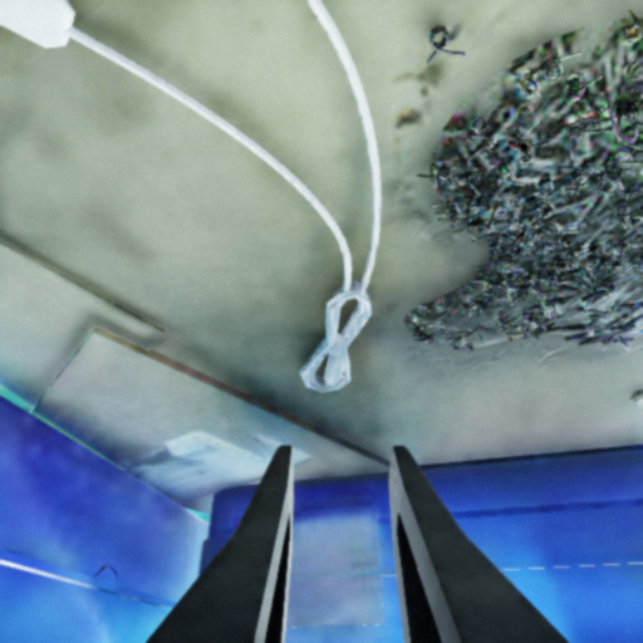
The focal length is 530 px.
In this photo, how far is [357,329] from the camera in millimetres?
143

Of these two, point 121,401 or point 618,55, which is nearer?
point 618,55

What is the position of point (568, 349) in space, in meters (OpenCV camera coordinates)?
(0.074, 0.009, 0.161)

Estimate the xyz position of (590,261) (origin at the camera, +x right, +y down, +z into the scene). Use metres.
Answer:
(0.060, -0.013, 0.118)

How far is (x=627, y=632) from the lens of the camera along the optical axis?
0.585ft

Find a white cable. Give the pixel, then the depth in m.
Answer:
[58,16], 0.081 m

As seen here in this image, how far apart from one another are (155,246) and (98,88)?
0.130ft

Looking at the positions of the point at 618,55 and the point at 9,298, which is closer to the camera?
the point at 618,55

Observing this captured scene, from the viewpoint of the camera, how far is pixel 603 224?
110 millimetres

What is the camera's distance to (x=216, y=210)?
11.7 centimetres

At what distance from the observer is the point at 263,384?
7.04 inches

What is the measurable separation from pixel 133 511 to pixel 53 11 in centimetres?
20.1

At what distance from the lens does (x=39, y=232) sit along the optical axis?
0.12m

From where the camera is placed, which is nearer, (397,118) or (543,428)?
(397,118)

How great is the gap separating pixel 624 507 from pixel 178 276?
182 mm

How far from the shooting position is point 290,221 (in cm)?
11.9

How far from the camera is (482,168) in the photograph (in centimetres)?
10.4

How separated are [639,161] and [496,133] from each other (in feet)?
0.09
